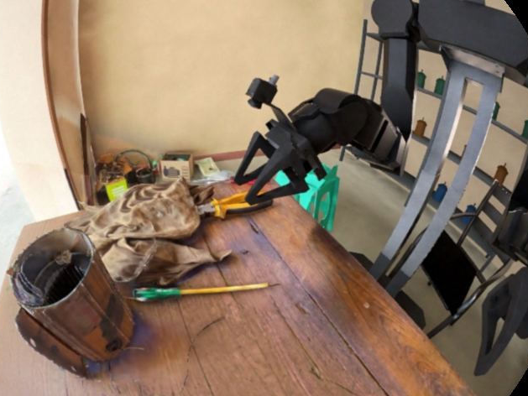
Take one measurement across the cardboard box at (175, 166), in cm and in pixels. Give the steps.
True size ≈ 31.1 cm
Endpoints: (161, 166), (193, 166)
Size in pixels = 193 - 161 = 32 px
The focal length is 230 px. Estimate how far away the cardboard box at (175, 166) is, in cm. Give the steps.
Distance from the camera = focal length · true size / size in pixels = 230 · 31.1 / 32 = 223.5 cm
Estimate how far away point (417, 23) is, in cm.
28.3
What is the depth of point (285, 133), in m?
0.268
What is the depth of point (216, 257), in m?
0.364
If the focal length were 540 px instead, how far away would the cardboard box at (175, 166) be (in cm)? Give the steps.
Distance from the camera = focal length · true size / size in pixels = 540 · 31.1 / 32 = 524.8 cm
